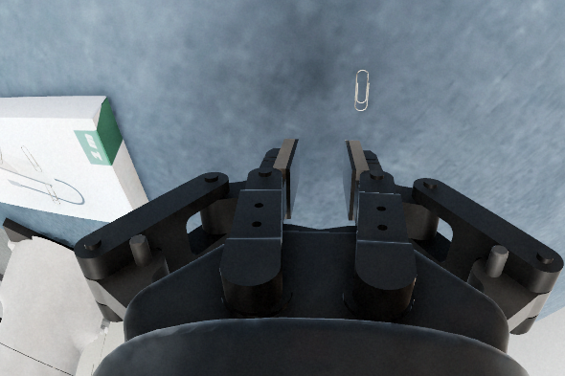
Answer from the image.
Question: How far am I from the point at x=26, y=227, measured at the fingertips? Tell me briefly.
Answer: Roughly 403 mm.

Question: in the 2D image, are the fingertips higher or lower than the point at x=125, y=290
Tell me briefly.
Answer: The fingertips are higher in the 2D image.

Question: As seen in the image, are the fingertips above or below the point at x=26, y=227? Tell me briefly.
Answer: The fingertips appear above the point at x=26, y=227 in the image.

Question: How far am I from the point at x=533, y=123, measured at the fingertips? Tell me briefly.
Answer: Roughly 159 mm.

